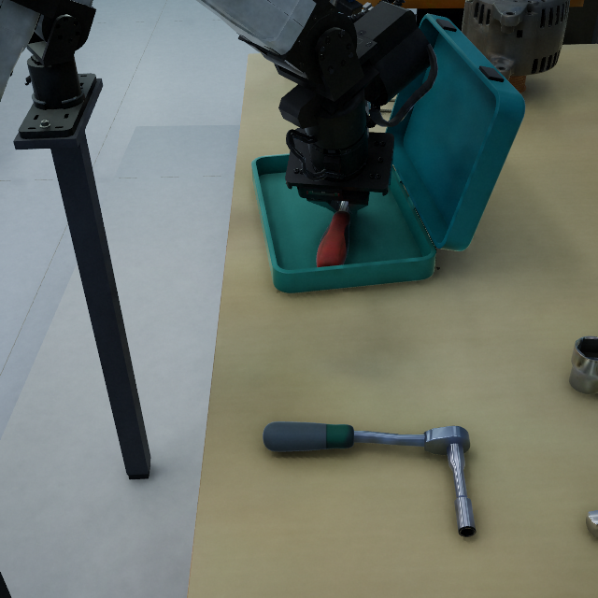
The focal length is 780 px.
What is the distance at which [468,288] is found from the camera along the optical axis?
2.494 ft

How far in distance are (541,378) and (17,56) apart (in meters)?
0.467

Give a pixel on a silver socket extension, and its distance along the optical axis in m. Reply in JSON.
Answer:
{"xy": [463, 514], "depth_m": 0.532}

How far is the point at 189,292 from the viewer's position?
79.47 inches

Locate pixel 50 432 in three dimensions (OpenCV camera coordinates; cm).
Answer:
(-51.7, 27.8, 163.6)

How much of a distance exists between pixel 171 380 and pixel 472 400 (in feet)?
3.934

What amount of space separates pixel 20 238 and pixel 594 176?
5.736 feet

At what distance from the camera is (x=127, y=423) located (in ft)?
4.704

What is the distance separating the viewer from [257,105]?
1.126 metres

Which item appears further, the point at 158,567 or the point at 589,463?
the point at 158,567

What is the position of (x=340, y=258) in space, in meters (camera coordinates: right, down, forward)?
(0.041, -0.040, 0.769)

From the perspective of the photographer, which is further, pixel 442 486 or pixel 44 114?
pixel 44 114

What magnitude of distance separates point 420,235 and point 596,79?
557 millimetres

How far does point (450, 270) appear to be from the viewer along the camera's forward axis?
785 millimetres

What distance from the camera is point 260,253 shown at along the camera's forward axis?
32.17 inches

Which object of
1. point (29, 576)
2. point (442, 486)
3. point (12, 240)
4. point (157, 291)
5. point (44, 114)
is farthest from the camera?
point (12, 240)

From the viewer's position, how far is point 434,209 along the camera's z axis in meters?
0.821

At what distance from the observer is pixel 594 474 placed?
0.574 m
